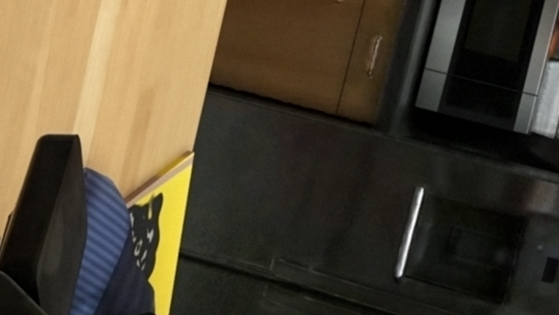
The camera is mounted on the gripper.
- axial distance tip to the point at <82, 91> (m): 0.314
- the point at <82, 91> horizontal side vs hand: left
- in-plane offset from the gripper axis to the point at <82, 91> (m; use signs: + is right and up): [-0.110, -0.173]
